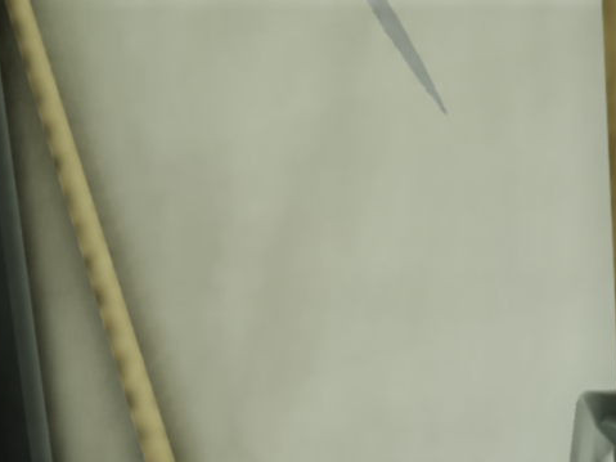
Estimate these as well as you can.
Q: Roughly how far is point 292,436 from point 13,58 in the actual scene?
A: 90 mm
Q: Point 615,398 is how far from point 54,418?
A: 106 mm
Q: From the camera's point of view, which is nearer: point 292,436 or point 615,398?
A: point 615,398
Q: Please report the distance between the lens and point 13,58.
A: 176 mm
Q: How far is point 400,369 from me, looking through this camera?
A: 172 mm
